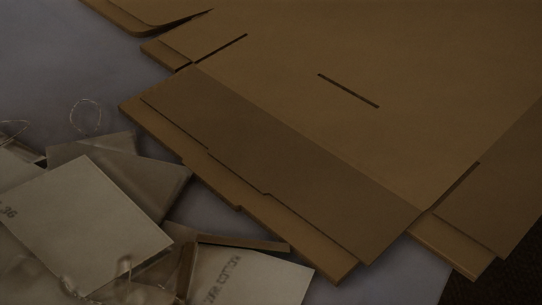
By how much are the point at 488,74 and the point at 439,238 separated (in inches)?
6.17

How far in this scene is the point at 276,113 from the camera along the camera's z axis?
0.38m

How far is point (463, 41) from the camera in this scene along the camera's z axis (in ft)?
1.44

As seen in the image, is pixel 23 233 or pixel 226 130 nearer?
pixel 23 233

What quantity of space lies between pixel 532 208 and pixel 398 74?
0.448 ft

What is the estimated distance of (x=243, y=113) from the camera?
38.1cm

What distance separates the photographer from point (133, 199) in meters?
0.33

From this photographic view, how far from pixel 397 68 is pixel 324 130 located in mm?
88

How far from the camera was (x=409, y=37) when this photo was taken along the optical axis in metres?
0.44

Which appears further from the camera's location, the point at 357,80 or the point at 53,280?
the point at 357,80

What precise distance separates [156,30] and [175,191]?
0.586 ft

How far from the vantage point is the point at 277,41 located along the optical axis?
0.44m

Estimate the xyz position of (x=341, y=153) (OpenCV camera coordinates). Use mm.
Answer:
(44, 1, 353)

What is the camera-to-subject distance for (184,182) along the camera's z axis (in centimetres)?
34.0

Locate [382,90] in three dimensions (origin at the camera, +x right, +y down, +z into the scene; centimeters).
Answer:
(7.8, -4.3, 39.7)

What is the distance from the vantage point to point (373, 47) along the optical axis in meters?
0.43
